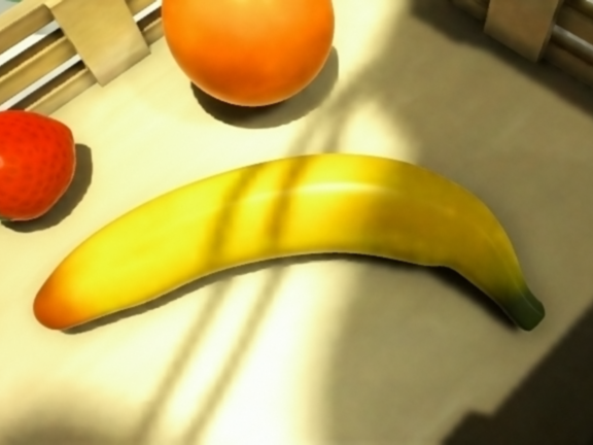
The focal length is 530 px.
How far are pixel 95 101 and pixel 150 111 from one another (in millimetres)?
31

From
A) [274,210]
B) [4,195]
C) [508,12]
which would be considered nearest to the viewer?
[274,210]

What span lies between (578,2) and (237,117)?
152mm

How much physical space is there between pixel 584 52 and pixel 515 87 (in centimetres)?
3.1

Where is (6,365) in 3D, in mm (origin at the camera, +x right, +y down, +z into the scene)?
(-111, 55, 209)

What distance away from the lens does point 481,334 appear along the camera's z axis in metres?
0.189

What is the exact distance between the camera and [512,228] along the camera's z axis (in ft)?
0.675

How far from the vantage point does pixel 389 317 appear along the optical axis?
0.645 feet

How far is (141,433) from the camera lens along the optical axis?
7.50 inches

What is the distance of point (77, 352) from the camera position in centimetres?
20.7

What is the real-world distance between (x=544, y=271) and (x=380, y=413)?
0.264ft

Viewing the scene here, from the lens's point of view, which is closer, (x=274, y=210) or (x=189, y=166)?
(x=274, y=210)

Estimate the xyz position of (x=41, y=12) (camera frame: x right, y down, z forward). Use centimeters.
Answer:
(-10.7, -8.8, 23.0)

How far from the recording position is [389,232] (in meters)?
0.182

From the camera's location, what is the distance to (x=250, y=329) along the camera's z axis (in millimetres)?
202

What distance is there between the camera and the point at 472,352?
0.613 ft

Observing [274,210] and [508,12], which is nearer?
[274,210]
